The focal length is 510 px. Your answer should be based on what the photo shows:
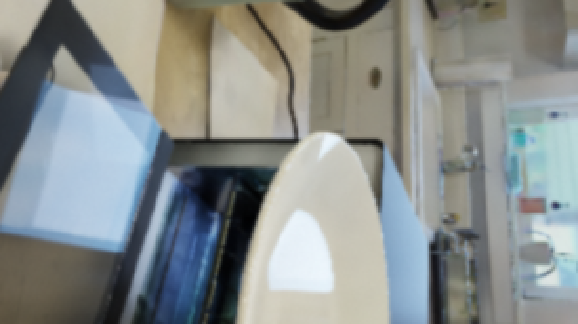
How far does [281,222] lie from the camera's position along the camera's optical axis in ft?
0.656

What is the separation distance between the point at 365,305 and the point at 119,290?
176mm

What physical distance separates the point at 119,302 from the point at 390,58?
1.523 meters

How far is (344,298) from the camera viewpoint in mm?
270

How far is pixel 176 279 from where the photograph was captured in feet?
1.399

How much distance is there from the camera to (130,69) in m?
0.410

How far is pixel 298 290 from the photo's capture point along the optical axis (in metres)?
0.217

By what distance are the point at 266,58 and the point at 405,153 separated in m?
0.990

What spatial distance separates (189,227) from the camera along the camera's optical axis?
0.447 meters

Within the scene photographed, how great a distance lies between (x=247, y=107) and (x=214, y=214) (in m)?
0.168

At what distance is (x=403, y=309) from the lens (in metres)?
0.402

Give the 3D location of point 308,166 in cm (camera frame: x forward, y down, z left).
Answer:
(20.7, 0.2, -0.7)

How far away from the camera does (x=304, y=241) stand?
0.742 ft

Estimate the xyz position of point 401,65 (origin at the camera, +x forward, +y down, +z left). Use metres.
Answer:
(1.665, -0.311, -0.359)

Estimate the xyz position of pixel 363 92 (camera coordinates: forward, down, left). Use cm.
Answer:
(174.8, -23.7, -24.9)

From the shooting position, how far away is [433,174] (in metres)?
2.023
